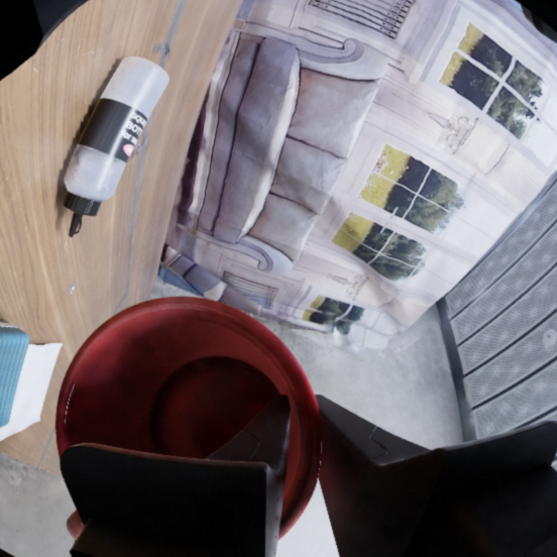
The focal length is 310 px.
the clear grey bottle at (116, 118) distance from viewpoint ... 25 cm
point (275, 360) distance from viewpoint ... 9 cm
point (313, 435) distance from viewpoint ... 8 cm
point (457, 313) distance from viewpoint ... 162 cm
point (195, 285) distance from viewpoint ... 100 cm
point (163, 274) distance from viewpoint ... 102 cm
